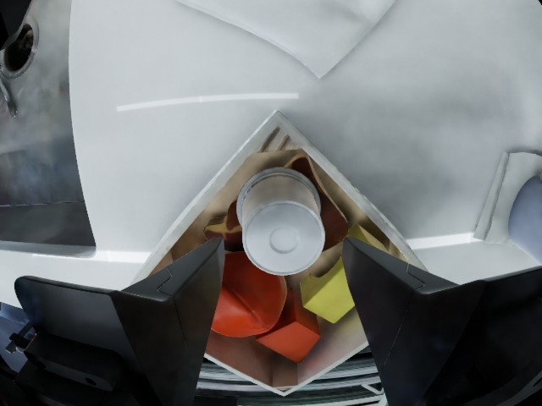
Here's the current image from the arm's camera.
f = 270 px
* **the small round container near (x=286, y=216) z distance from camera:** 117 millimeters
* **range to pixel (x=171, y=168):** 170 millimeters
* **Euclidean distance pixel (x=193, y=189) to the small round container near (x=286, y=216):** 83 millimeters
